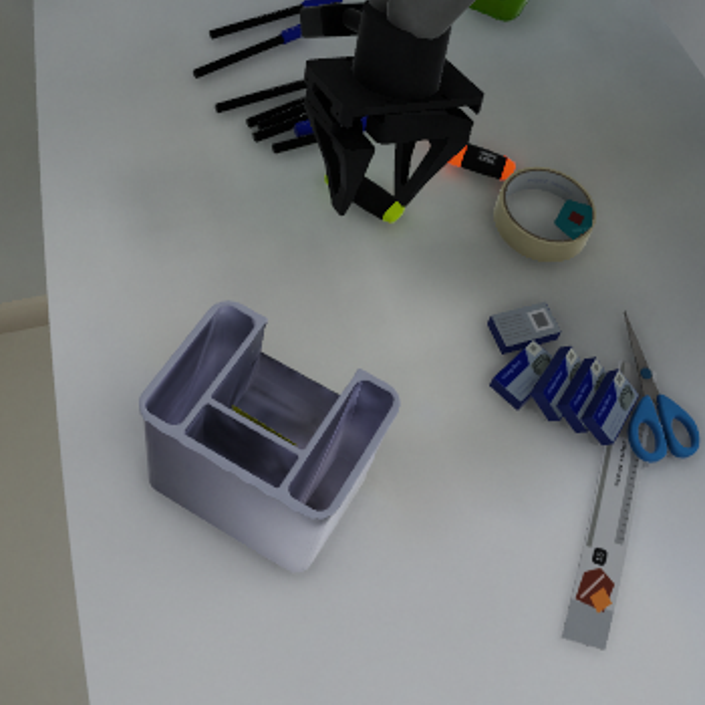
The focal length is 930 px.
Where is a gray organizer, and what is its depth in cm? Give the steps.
Pixel: (232, 426)
Endpoints: (160, 370), (358, 489)
Size in the image = sqrt((358 - 160)^2 + (489 - 370)^2) = 231 px
Physical size: about 14.1 cm
Depth = focal length * physical size / size in the image = 930 * 14.1 / 231 = 56.8 cm
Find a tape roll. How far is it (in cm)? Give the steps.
Pixel: (550, 206)
Endpoints: (499, 194), (590, 235)
Size in the image = sqrt((590 - 499)^2 + (235 - 194)^2) = 100 px
Physical size: about 8.4 cm
Depth = focal length * physical size / size in the image = 930 * 8.4 / 100 = 78.1 cm
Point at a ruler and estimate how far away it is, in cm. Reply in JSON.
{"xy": [589, 601], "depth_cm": 56.8}
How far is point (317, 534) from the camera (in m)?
0.539
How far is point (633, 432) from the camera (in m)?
0.636
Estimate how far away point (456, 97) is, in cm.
56.6
